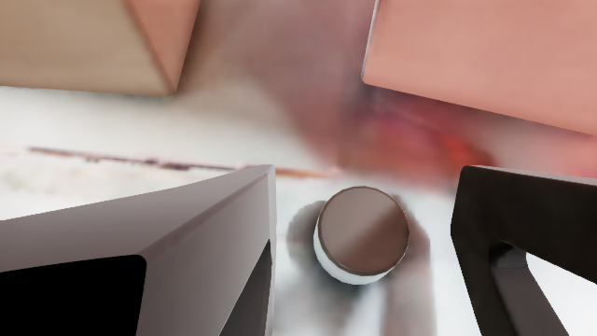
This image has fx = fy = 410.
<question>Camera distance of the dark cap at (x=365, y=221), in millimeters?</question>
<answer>74 mm</answer>
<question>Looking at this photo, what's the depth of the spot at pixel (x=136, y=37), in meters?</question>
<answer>0.077 m</answer>
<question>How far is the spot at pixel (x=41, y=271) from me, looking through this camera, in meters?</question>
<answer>0.028 m</answer>
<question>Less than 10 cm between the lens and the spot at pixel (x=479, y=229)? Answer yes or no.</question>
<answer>yes</answer>
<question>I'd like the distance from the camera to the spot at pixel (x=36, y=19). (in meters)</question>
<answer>0.074 m</answer>
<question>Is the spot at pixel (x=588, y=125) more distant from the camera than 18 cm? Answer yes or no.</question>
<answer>no</answer>
